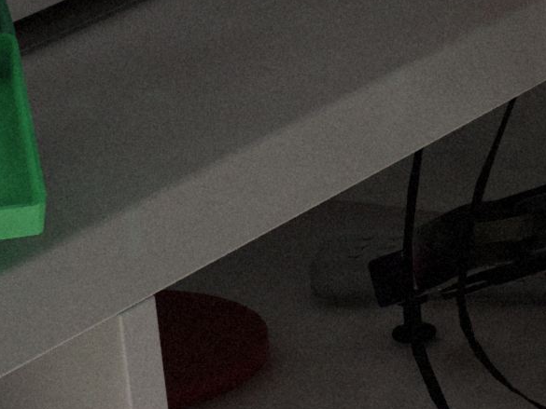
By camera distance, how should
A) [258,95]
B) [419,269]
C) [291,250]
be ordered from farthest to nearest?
[291,250] → [419,269] → [258,95]

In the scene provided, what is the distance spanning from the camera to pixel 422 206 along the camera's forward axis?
1830mm

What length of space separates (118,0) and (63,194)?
231 millimetres

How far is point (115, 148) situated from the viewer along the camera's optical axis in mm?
1297

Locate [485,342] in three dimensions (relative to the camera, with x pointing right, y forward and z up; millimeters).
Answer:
(94, 1644, -61)

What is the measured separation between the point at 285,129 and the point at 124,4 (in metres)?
0.194

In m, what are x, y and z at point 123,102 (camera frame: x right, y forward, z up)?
(-0.054, 1.352, 0.037)

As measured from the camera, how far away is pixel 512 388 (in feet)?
4.904

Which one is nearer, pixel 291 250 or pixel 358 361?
pixel 358 361

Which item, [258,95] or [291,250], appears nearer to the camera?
[258,95]

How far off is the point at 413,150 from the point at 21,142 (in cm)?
22.8

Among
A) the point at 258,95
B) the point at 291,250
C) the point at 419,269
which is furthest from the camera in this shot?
the point at 291,250

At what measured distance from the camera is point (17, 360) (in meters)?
1.192

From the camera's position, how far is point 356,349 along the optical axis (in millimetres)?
1651

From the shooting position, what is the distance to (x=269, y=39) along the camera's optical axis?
55.62 inches

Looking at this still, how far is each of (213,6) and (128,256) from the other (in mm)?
252

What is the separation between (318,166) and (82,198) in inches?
4.32

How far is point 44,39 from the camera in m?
1.436

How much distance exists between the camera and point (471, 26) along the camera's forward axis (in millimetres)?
1401

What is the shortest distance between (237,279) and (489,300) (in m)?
0.132

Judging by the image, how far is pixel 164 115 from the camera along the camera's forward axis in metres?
1.329

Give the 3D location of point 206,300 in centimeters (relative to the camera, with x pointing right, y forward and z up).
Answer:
(-3.0, 170.3, -4.4)
